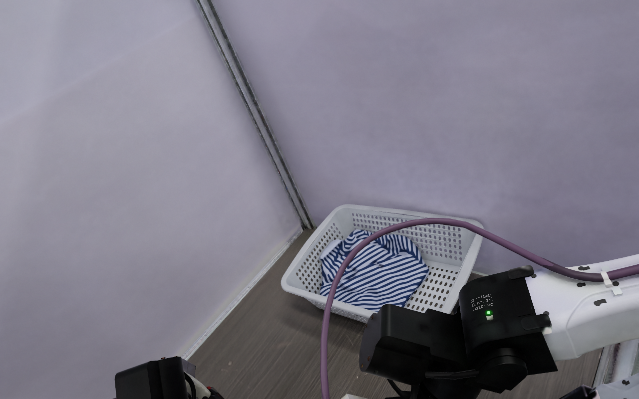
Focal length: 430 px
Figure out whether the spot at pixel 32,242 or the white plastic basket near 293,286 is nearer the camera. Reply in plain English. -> Pretty sure it's the spot at pixel 32,242.
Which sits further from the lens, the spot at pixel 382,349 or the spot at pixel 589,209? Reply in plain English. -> The spot at pixel 589,209 is farther.
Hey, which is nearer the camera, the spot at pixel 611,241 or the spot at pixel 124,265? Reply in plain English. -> The spot at pixel 611,241 is nearer the lens.
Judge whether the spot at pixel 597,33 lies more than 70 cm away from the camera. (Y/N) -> N.
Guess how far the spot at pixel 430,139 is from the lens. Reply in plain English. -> Around 76.6 cm.
